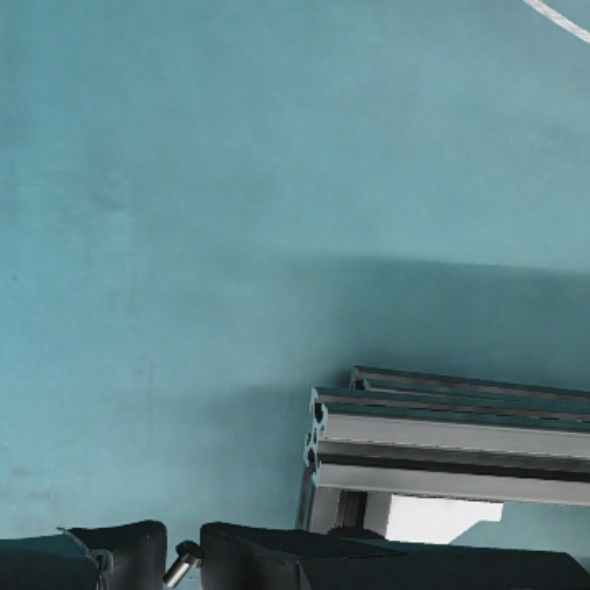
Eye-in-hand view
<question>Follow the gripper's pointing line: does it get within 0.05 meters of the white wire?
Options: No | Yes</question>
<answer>No</answer>
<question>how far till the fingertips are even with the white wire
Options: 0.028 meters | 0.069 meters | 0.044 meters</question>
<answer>0.069 meters</answer>
